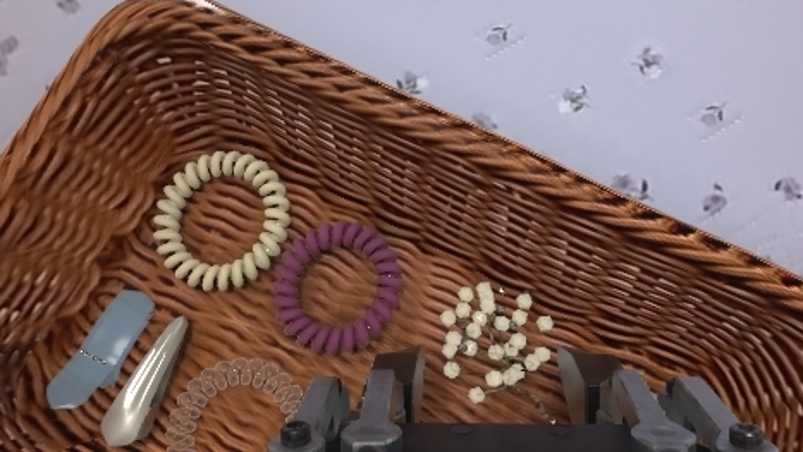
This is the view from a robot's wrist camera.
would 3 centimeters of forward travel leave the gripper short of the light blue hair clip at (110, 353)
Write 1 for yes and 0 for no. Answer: 0
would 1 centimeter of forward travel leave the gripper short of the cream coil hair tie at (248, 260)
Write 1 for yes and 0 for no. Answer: 1
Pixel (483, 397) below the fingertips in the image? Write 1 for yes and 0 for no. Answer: 1.
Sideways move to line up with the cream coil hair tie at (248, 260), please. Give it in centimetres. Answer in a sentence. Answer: Measured sideways from the fingers, the position of the cream coil hair tie at (248, 260) is 9.2 centimeters to the left.
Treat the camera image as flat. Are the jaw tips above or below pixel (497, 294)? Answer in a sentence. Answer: The jaw tips appear below pixel (497, 294) in the camera image.
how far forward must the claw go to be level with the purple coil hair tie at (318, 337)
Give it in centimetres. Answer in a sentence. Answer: Ignoring sideways offset, the purple coil hair tie at (318, 337) is ahead of the fingertips along the tool axis by 1.2 centimeters.
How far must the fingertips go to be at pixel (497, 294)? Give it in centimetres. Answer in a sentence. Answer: From the fingertips, the distance to pixel (497, 294) comes to 3.2 centimeters.
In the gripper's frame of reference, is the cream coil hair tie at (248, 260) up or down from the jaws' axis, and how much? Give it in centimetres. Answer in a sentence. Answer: Looking through the wrist camera, the vertical separation between the gripper's forward line and the cream coil hair tie at (248, 260) is 2.8 centimeters up.
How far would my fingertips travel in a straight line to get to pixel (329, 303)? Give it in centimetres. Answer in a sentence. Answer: The straight-line distance between the gripper tips and pixel (329, 303) is 6.8 centimeters.
